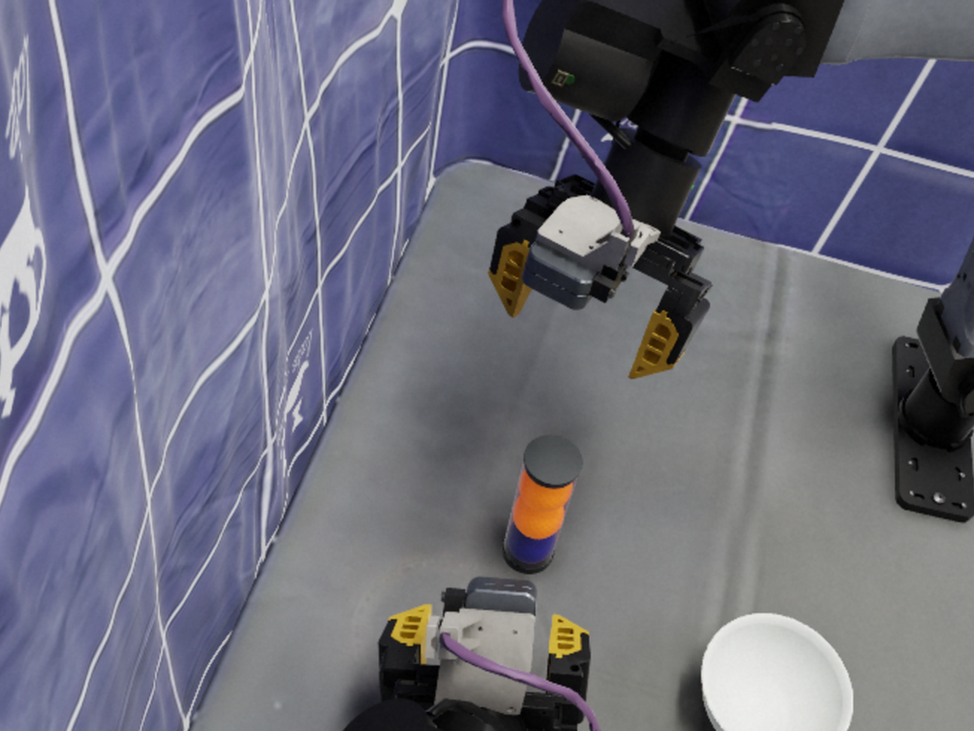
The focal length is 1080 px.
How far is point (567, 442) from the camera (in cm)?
77.0
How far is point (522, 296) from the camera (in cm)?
72.6
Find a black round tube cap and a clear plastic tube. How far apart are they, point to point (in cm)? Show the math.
Black round tube cap: pixel (548, 466), depth ≈ 75.5 cm
Clear plastic tube: pixel (518, 549), depth ≈ 83.0 cm
Gap in the image plane ≈ 7.1 cm
Depth gap = 83.0 - 75.5 = 7.5 cm
Total distance = sqrt(gap in the image plane^2 + depth gap^2) = sqrt(7.1^2 + 7.5^2) = 10.3 cm
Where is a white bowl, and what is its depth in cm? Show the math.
Position in the image: (795, 692)
Edge pixels: (702, 688), (851, 688)
Apparent span = 851 - 702 = 149 px
Real span ≈ 11.3 cm
Depth = focal length * real span / apparent span = 1080 * 11.3 / 149 = 81.9 cm
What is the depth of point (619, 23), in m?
0.588
